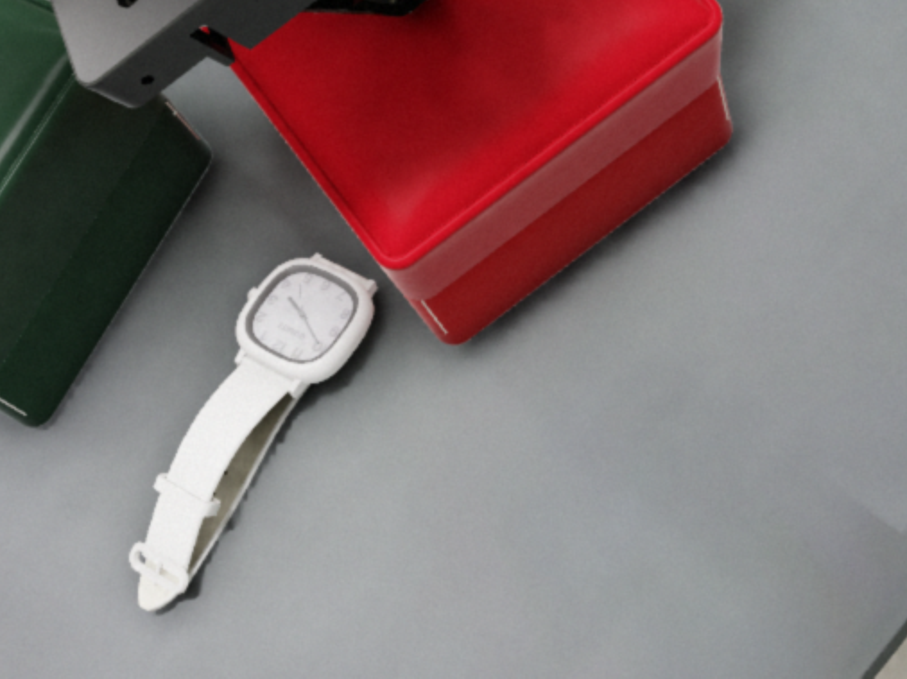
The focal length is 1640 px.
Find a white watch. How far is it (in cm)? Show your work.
Location: (199, 491)
Opposite edges: (130, 563), (340, 266)
Apparent size = √((340 − 130)² + (563 − 266)²) = 364 px
Actual size ≈ 9.8 cm
Distance from the camera = focal length × actual size / apparent size = 1640 × 9.8 / 364 = 44.2 cm
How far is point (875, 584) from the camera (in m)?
0.40
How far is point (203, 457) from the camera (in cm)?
43.5
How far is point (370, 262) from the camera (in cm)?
46.8
